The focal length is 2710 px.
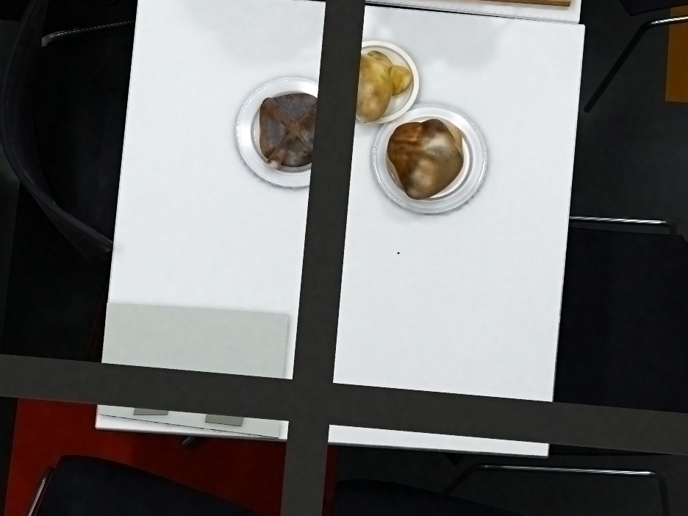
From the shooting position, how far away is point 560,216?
4474mm

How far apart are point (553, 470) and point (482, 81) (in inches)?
26.96

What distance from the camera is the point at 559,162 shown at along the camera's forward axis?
4.496 meters

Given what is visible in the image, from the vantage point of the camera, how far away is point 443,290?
4.438m

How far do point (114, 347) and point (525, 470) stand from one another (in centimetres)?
76.9

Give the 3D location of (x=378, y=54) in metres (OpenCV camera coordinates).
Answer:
(0.058, -0.339, 4.511)

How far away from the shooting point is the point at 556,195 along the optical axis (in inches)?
176.46

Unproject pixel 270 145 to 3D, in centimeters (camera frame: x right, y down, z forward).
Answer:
(-12.1, -18.4, 446.0)

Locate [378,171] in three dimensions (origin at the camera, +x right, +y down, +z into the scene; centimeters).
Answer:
(5.6, -14.2, 447.2)

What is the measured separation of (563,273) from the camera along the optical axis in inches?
175.21

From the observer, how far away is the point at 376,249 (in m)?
4.452

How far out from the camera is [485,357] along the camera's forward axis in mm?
4412

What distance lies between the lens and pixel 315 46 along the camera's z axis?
4.534 metres

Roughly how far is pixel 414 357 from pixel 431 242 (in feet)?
0.643

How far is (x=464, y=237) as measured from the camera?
4461mm

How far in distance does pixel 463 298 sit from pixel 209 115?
0.520 meters

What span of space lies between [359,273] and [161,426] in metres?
0.411

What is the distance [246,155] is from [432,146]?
12.37 inches
